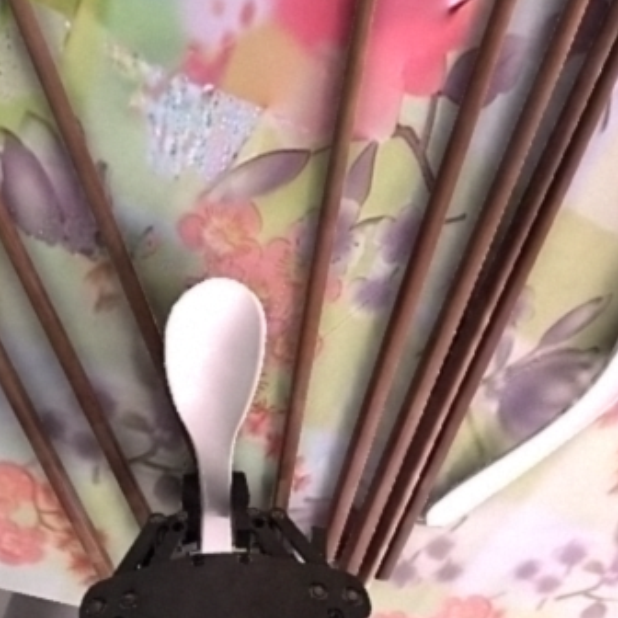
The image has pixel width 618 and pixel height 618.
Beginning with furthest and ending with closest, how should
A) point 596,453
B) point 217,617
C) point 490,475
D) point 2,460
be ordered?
1. point 596,453
2. point 490,475
3. point 2,460
4. point 217,617

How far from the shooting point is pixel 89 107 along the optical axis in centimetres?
13.0

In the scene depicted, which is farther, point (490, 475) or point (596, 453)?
point (596, 453)

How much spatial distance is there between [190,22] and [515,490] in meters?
0.241

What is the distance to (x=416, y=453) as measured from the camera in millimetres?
174

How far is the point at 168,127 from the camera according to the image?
139mm

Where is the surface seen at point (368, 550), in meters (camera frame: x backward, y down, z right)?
(-0.173, 0.127, 0.030)

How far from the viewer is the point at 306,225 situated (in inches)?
6.19

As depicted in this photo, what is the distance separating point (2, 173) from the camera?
0.396 ft

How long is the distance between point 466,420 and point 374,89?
13.8 cm

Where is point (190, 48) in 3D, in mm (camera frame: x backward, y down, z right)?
(-141, -80, -44)

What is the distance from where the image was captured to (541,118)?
0.182m

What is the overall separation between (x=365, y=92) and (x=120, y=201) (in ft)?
0.301

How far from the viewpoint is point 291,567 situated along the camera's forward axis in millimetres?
103

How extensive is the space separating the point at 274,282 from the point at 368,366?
0.056 metres

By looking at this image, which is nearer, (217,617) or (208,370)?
(217,617)

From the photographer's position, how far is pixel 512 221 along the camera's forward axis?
17.8 centimetres
